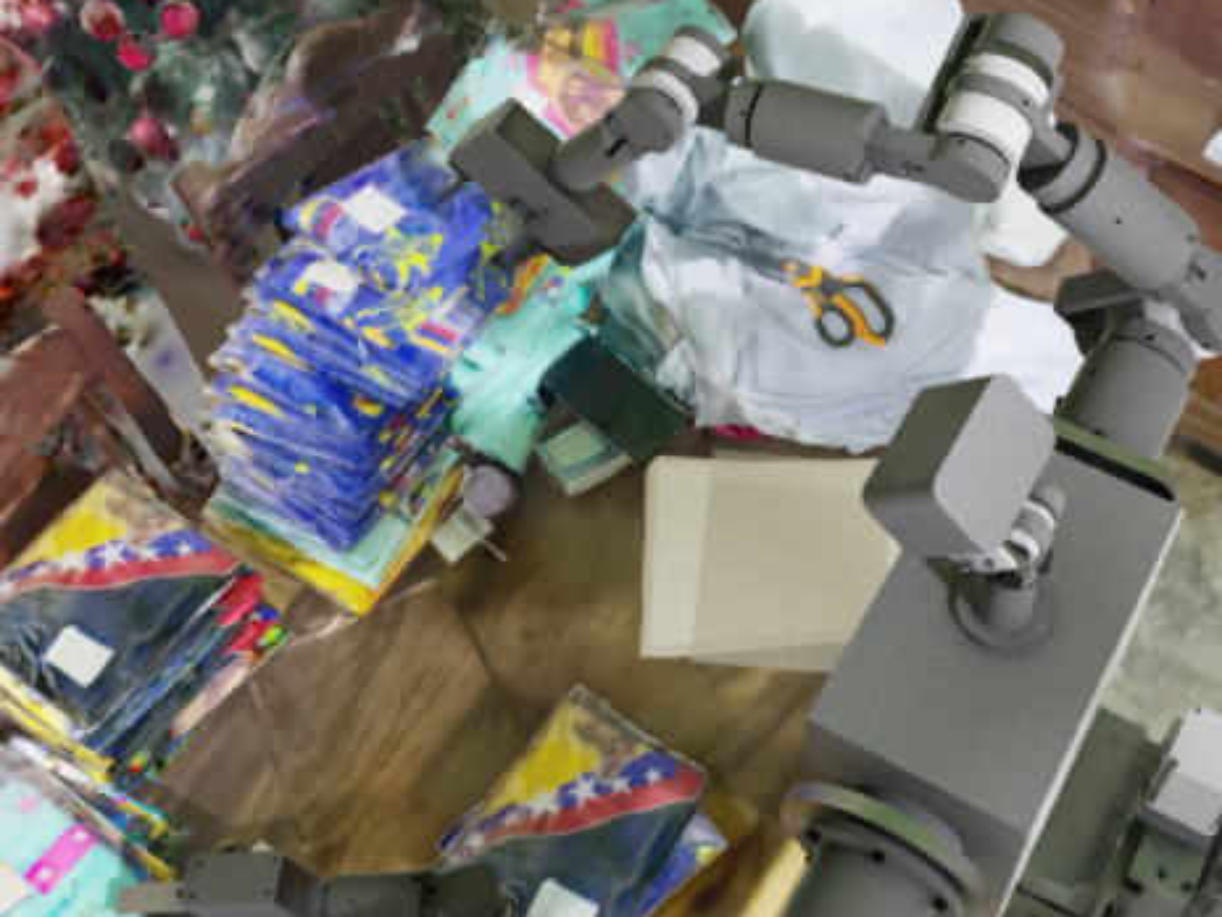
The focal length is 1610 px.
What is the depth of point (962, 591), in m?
1.170
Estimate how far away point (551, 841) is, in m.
1.510
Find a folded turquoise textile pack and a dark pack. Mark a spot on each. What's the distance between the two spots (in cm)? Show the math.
Folded turquoise textile pack: at (25, 857), depth: about 142.3 cm
Dark pack: at (61, 644), depth: about 146.2 cm
Difference in the image plane: about 18.3 cm
Depth difference = 146.2 - 142.3 = 3.9 cm
Total distance = sqrt(difference in the image plane^2 + depth difference^2) = sqrt(18.3^2 + 3.9^2) = 18.7 cm
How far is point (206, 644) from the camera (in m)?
1.542
